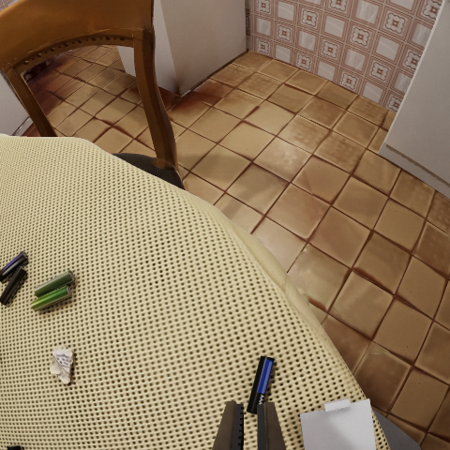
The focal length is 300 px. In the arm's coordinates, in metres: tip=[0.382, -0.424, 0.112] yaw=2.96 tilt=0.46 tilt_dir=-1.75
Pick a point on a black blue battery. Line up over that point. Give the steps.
Black blue battery: pixel (261, 385)
Where the gripper would land: (252, 402)
Error right in the picture ≈ 0.006 m
Error up in the picture ≈ 0.012 m
Picture right, in the arm's axes = (cos(yaw), sin(yaw)) = (cos(2.96), sin(2.96)) = (-0.984, 0.181)
Picture up, in the arm's axes = (-sin(yaw), cos(yaw)) = (-0.181, -0.984)
Move = error right · picture right + error up · picture up = 0.006 · (-0.984, 0.181) + 0.012 · (-0.181, -0.984) = (-0.008, -0.011) m
New position = tip + move = (0.382, -0.424) + (-0.008, -0.011) = (0.374, -0.435) m
Distance to move = √((-0.008)² + (-0.011)²) = 0.014 m
Lined up to begin with (within 0.02 m)? 0.014 < 0.02, so yes
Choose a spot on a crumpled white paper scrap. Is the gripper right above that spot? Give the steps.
Crumpled white paper scrap: pixel (63, 368)
Where the gripper would land: (252, 402)
Error right in the picture ≈ -0.155 m
Error up in the picture ≈ 0.008 m
Picture right, in the arm's axes = (cos(yaw), sin(yaw)) = (cos(2.96), sin(2.96)) = (-0.984, 0.181)
Picture up, in the arm's axes = (-sin(yaw), cos(yaw)) = (-0.181, -0.984)
Move = error right · picture right + error up · picture up = -0.155 · (-0.984, 0.181) + 0.008 · (-0.181, -0.984) = (0.151, -0.036) m
New position = tip + move = (0.382, -0.424) + (0.151, -0.036) = (0.533, -0.460) m
Distance to move = √(0.151² + (-0.036)²) = 0.155 m
Lined up (within 0.02 m)? 0.155 ≥ 0.02, so no
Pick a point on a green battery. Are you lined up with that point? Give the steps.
Green battery: pixel (50, 297)
Where the gripper would land: (252, 402)
Error right in the picture ≈ -0.176 m
Error up in the picture ≈ 0.067 m
Picture right, in the arm's axes = (cos(yaw), sin(yaw)) = (cos(2.96), sin(2.96)) = (-0.984, 0.181)
Picture up, in the arm's axes = (-sin(yaw), cos(yaw)) = (-0.181, -0.984)
Move = error right · picture right + error up · picture up = -0.176 · (-0.984, 0.181) + 0.067 · (-0.181, -0.984) = (0.161, -0.098) m
New position = tip + move = (0.382, -0.424) + (0.161, -0.098) = (0.543, -0.522) m
Distance to move = √(0.161² + (-0.098)²) = 0.188 m
Lined up (within 0.02 m)? 0.188 ≥ 0.02, so no
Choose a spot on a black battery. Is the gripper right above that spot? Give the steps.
Black battery: pixel (7, 293)
Where the gripper would land: (252, 402)
Error right in the picture ≈ -0.236 m
Error up in the picture ≈ 0.065 m
Picture right, in the arm's axes = (cos(yaw), sin(yaw)) = (cos(2.96), sin(2.96)) = (-0.984, 0.181)
Picture up, in the arm's axes = (-sin(yaw), cos(yaw)) = (-0.181, -0.984)
Move = error right · picture right + error up · picture up = -0.236 · (-0.984, 0.181) + 0.065 · (-0.181, -0.984) = (0.220, -0.107) m
New position = tip + move = (0.382, -0.424) + (0.220, -0.107) = (0.602, -0.531) m
Distance to move = √(0.220² + (-0.107)²) = 0.245 m
Lined up (within 0.02 m)? 0.245 ≥ 0.02, so no
